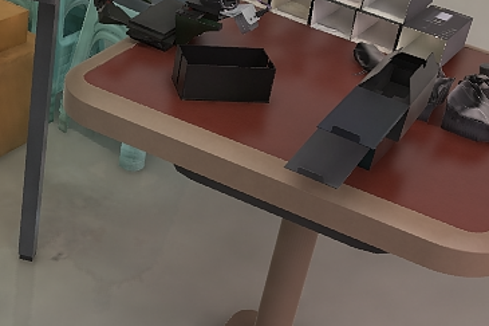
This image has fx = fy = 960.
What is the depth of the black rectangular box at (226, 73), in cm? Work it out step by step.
Actual size ≈ 19.7 cm
Endpoints: (172, 71), (274, 75)
Apparent size = √((274 - 172)² + (75 - 71)²) = 102 px
Depth = focal length × actual size / apparent size = 960 × 19.7 / 102 = 185.4 cm
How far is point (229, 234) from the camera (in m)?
2.88
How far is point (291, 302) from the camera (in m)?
2.27
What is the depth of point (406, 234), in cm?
156.1
